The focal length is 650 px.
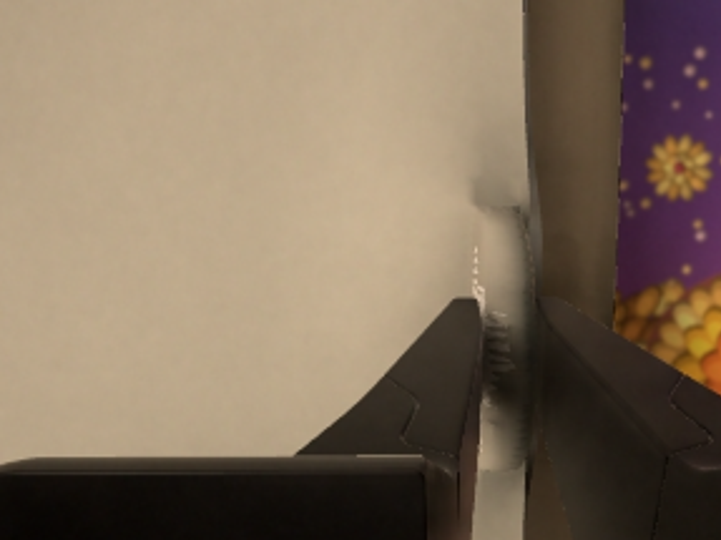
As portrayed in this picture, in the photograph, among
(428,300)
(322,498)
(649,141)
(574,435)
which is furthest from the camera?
(649,141)

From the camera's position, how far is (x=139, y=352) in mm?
146

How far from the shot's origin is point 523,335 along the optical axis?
0.099m

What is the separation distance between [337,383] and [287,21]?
7.2 centimetres

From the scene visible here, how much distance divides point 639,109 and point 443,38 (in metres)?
0.053

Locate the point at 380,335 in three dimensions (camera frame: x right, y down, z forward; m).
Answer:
(0.004, 0.013, 0.125)

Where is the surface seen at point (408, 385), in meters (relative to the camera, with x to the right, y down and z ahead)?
(0.006, 0.013, 0.073)

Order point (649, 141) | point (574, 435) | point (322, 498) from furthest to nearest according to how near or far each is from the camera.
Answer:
point (649, 141), point (574, 435), point (322, 498)

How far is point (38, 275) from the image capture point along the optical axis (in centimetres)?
15.2

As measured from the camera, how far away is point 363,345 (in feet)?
0.418

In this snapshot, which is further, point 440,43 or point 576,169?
point 576,169

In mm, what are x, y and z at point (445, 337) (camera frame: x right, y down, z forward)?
(12, 9, 87)

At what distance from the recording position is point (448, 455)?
5.8cm

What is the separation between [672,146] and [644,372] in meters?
0.087

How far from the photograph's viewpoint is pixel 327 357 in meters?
0.131

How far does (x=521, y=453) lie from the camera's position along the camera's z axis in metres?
0.104

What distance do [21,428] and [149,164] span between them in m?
0.069

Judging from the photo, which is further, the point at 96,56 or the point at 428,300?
the point at 96,56

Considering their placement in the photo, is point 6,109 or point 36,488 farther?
point 6,109

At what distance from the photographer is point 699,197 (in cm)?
14.0

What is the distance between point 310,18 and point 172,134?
1.48 inches

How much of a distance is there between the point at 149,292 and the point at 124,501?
11.1 cm

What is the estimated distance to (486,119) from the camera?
0.375ft
